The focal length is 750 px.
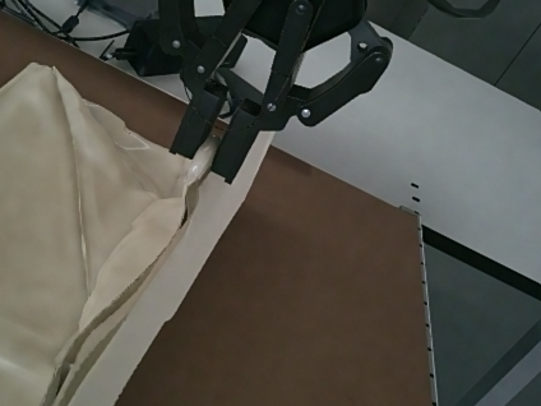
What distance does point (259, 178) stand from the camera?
93.0 cm

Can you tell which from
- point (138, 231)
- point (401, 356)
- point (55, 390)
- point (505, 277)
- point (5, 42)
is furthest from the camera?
point (505, 277)

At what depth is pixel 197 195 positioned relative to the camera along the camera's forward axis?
1.389 feet

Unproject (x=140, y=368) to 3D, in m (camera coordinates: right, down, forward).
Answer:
(-0.107, 0.136, 0.613)

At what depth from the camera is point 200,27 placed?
3.585 feet

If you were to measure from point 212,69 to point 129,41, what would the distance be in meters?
0.653

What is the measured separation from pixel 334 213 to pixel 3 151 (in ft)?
1.371

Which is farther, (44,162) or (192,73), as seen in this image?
(44,162)

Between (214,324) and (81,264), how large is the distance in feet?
0.447

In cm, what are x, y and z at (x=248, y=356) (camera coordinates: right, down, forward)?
(-2.1, 14.0, 68.3)

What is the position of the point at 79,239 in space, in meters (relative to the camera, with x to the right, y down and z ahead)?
(-0.175, 0.034, 0.677)

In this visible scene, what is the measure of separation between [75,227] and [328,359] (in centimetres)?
27.4

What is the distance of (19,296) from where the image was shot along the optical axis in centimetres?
59.5

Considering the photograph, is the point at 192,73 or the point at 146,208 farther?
the point at 146,208

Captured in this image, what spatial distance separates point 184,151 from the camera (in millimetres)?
434

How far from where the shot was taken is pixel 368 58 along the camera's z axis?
0.381m

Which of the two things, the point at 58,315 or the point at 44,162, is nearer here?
the point at 58,315

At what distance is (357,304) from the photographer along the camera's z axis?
2.706 feet

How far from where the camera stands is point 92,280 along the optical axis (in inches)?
24.96

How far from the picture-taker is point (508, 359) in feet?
4.163

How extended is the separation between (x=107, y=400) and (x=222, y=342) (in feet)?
0.965

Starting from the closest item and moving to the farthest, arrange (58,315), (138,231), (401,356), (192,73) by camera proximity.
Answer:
1. (192,73)
2. (58,315)
3. (138,231)
4. (401,356)

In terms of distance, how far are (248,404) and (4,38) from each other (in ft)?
1.802
